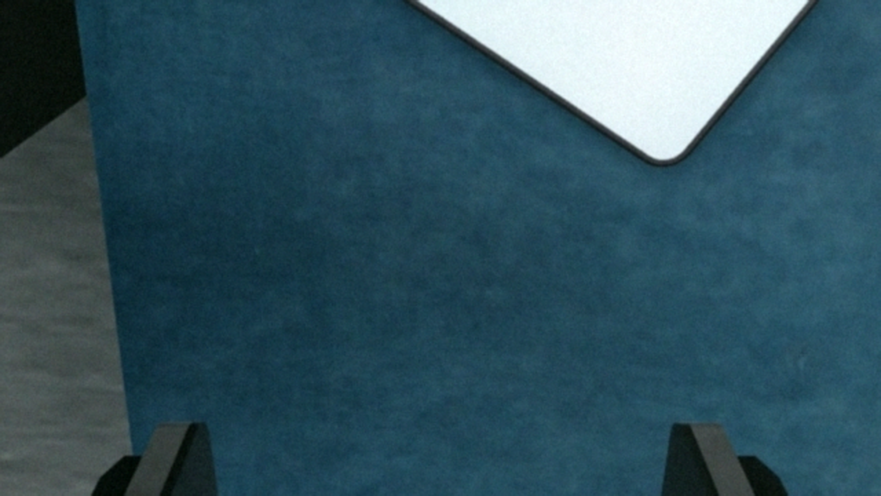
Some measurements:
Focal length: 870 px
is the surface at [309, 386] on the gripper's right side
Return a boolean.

False

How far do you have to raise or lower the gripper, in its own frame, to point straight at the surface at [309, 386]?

0.144 m down.

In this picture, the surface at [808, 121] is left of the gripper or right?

Right.

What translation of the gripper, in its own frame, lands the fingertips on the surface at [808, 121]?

0.148 m right / 0.014 m down / 0.220 m forward.

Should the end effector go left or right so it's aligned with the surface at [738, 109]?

Right.

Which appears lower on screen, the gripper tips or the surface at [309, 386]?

The gripper tips.

